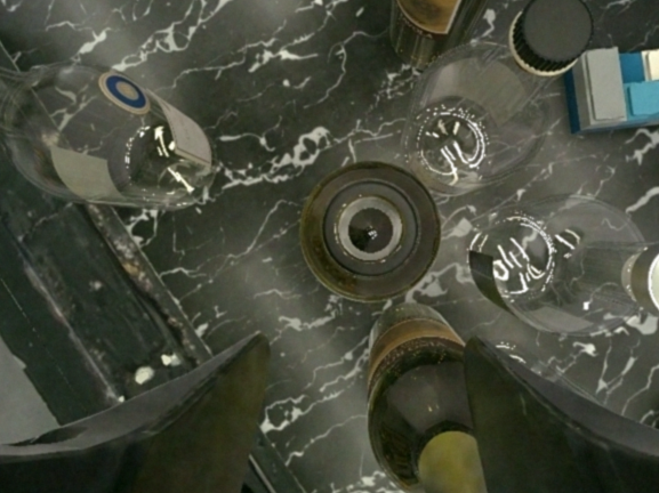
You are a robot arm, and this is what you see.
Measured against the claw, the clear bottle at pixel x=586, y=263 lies right.
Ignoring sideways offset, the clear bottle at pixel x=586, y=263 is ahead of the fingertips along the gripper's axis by 8.3 centimeters.
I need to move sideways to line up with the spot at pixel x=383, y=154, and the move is 0.9 centimeters right.
